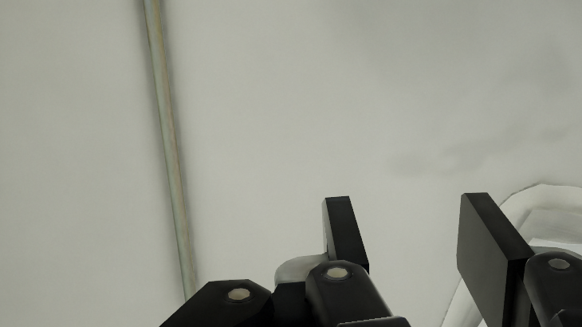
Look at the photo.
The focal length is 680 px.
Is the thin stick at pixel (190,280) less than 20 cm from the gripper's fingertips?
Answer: yes
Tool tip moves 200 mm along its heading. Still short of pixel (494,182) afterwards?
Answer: no
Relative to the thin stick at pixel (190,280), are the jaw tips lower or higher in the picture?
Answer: higher
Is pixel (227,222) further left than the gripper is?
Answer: yes
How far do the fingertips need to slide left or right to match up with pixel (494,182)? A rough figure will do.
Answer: 6 cm to the right
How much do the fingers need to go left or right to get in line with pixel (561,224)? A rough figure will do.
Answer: 9 cm to the right
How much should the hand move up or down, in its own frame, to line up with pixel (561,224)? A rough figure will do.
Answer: 5 cm down
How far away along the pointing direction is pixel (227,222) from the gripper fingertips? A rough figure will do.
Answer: approx. 8 cm
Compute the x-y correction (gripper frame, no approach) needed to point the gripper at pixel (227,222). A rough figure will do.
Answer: 5 cm to the left / 3 cm down
